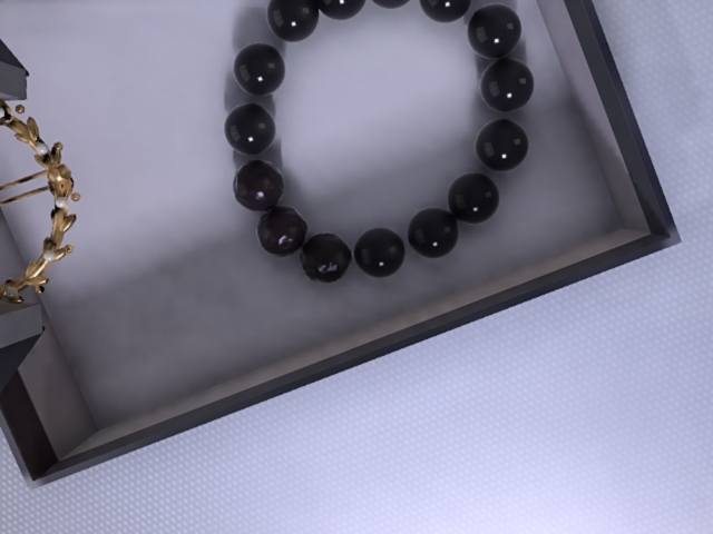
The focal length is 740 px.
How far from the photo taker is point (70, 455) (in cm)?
20.9

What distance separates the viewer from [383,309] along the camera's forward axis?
0.730 feet

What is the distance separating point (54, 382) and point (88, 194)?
5.7 centimetres

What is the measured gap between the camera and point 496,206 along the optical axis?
0.677ft

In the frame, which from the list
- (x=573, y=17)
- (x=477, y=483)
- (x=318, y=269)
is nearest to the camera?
(x=573, y=17)

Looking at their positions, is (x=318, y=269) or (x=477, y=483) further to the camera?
(x=477, y=483)

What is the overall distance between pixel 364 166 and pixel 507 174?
0.137 feet

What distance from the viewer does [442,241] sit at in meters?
0.20

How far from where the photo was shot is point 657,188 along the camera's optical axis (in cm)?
17.3

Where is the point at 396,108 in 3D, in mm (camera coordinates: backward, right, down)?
(-216, 12, -46)

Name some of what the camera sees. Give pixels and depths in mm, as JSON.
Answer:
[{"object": "black large bead bracelet", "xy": [330, 247], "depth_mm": 208}, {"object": "gold round hair clip", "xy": [11, 289], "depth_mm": 151}]

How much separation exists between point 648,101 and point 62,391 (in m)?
0.19

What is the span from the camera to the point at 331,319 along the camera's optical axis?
0.22 metres

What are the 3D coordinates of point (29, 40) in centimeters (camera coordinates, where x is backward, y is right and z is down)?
(-22.2, -9.8, -6.8)

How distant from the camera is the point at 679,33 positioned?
8.30 inches

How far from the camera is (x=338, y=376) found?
22.9cm

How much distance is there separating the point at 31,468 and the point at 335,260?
9.8 centimetres
